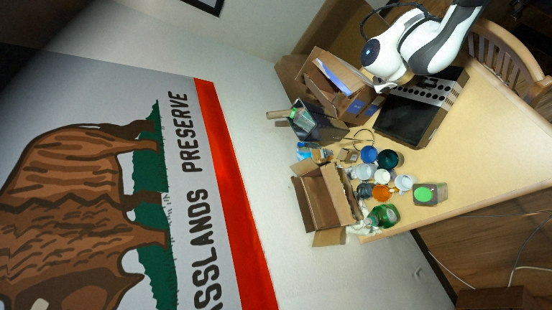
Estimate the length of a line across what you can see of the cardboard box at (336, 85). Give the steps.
Real span ≈ 47.8 cm
Edges: (306, 61), (372, 114)
Span in the image = sqrt((372 - 306)^2 + (114 - 61)^2) = 85 px
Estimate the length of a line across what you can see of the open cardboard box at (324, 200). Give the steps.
Real span ≈ 40.5 cm
Edges: (307, 157), (340, 237)
Span in the image = sqrt((340 - 307)^2 + (237 - 157)^2) = 87 px
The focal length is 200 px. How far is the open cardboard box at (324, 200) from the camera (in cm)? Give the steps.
Depth = focal length * real span / span in the image = 200 * 40.5 / 87 = 93.1 cm
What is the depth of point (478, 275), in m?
1.36
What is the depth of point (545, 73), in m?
1.17
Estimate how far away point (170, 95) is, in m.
1.02
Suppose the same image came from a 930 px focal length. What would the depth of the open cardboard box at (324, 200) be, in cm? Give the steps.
Depth = focal length * real span / span in the image = 930 * 40.5 / 87 = 432.9 cm
